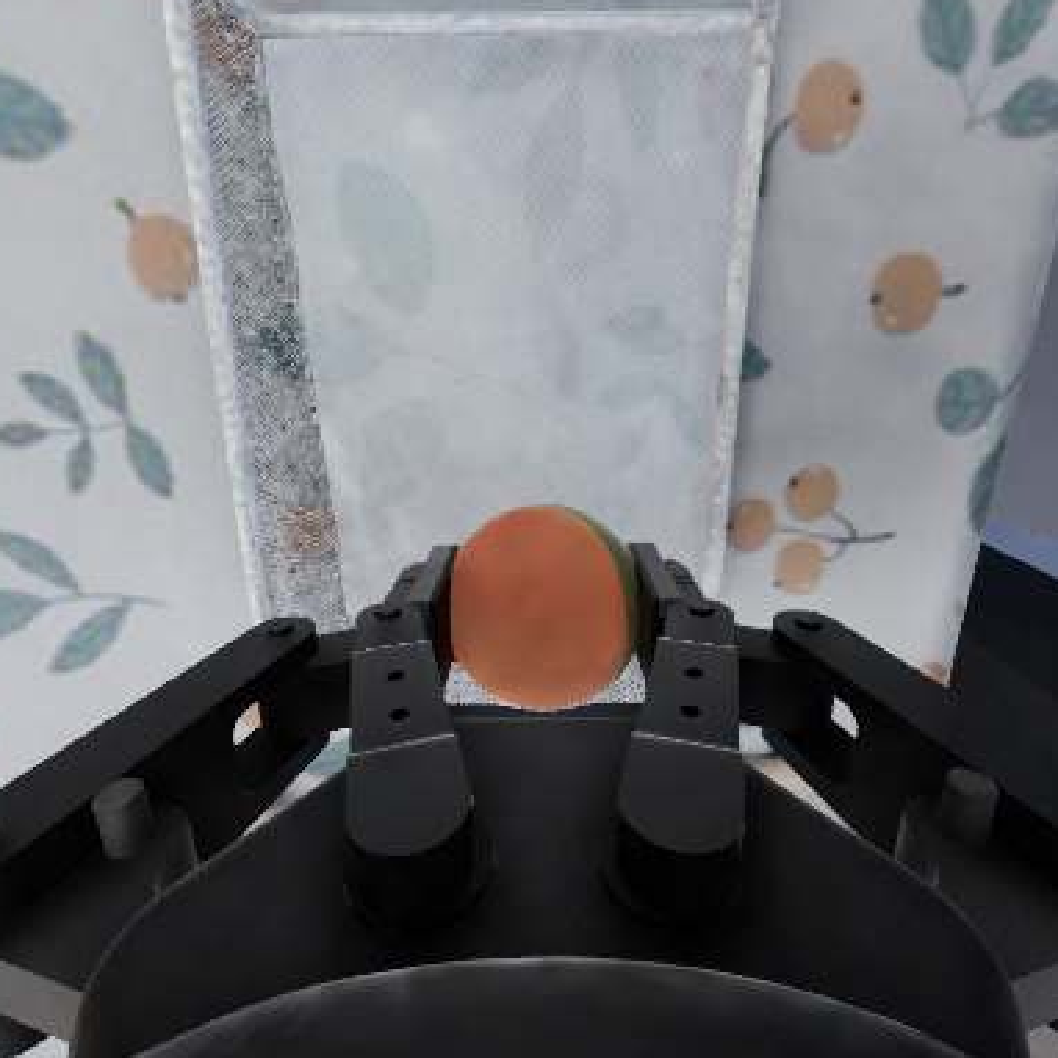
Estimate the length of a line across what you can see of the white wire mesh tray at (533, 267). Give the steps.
Actual span ~ 15.9 cm
Edges: (197, 248), (758, 201)
Apparent span = sqrt((758 - 197)**2 + (248 - 201)**2) = 563 px
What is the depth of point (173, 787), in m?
0.079
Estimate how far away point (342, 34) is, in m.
0.164
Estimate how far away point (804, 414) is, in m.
0.203
